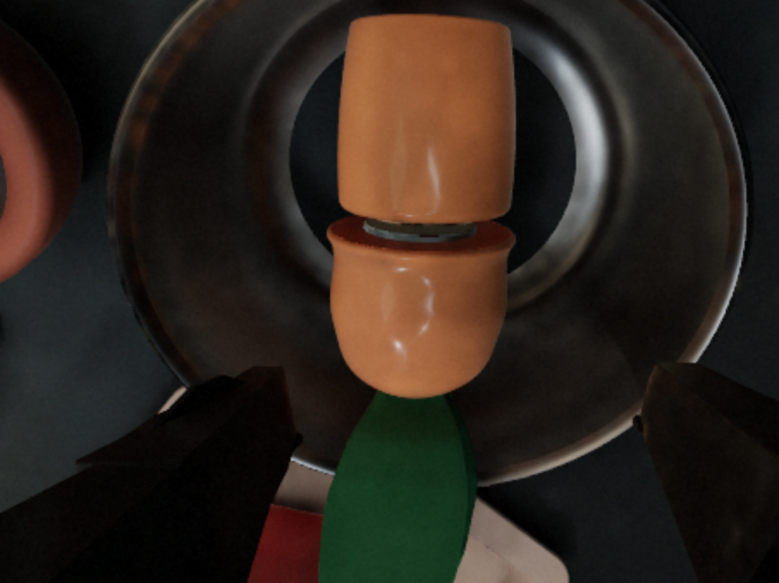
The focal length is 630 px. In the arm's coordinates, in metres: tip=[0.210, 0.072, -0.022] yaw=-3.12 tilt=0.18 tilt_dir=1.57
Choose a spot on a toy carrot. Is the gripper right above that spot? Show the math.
Toy carrot: at (396, 322)
Spot straight below the gripper: (461, 301)
Offset right in the image ~ -0.012 m
Offset up in the image ~ -0.003 m
Image right, in the arm's axes = (cos(yaw), sin(yaw)) = (cos(-3.12), sin(-3.12)) = (-1.000, -0.022)
Image up, in the arm's axes = (-sin(yaw), cos(yaw)) = (0.022, -1.000)
Move = offset right * image right + offset up * image up = -0.012 * (-1.000, -0.022) + (-0.003) * (0.022, -1.000) = (0.012, 0.003) m
Goal = tip + move = (0.210, 0.072) + (0.012, 0.003) = (0.222, 0.075) m
Length of the move = sqrt(0.012**2 + 0.003**2) = 0.012 m
Lined up (within 0.02 m)? 0.012 < 0.02, so yes
